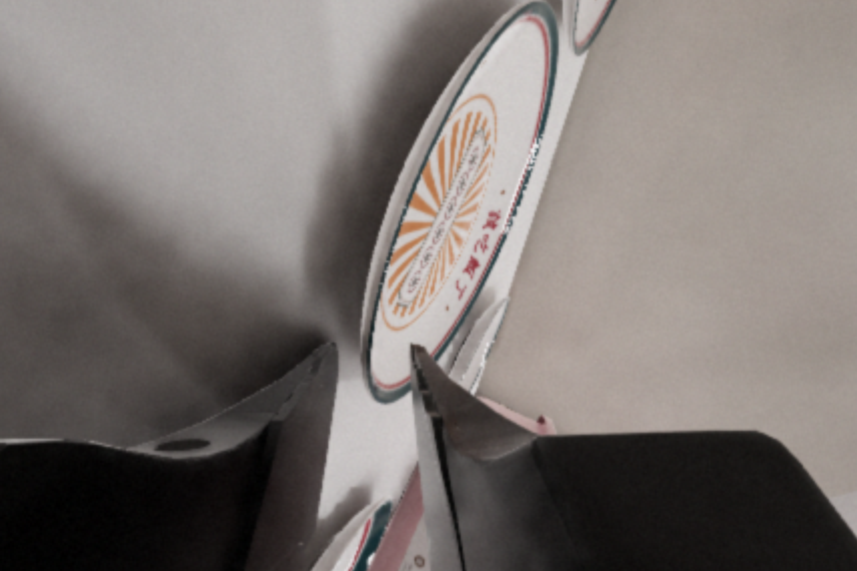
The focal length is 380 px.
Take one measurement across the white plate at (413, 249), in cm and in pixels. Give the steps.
Real size ≈ 15.1 cm
Edge pixels: (371, 398), (541, 0)
Size in the image = sqrt((541 - 371)^2 + (398 - 0)^2) = 433 px
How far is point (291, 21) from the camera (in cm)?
7.2
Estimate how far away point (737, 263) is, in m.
0.439
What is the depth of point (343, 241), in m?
0.121
